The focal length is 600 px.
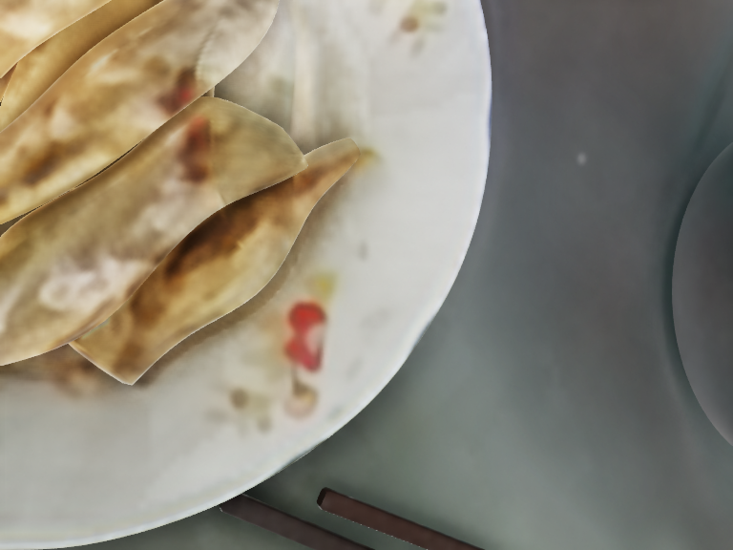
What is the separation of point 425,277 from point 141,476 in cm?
7.9

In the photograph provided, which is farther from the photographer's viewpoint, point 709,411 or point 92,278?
point 709,411

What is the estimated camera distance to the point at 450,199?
15.4 centimetres

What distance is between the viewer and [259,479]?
5.13 inches

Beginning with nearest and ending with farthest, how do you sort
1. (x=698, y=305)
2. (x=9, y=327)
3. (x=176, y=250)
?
(x=9, y=327) < (x=176, y=250) < (x=698, y=305)

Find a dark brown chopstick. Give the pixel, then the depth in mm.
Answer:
(347, 507), 176 mm

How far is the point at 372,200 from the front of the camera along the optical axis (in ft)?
0.514

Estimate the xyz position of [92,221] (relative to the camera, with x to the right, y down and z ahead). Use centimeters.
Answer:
(-5.9, -1.2, 12.8)

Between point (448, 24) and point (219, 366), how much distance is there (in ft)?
0.344

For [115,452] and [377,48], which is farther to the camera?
[377,48]

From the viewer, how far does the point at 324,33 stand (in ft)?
0.537

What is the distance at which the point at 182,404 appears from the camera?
0.137m

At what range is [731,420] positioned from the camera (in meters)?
0.201

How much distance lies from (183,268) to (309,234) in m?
0.035

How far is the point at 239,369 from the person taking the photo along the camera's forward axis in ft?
0.466

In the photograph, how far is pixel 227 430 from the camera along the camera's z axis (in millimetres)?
135

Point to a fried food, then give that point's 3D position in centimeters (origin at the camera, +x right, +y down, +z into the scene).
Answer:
[160, 52], at (-4.7, -5.0, 13.5)

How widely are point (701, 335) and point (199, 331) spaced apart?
0.164 m

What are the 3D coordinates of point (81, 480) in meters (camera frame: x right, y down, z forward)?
(-0.059, 0.043, 0.124)
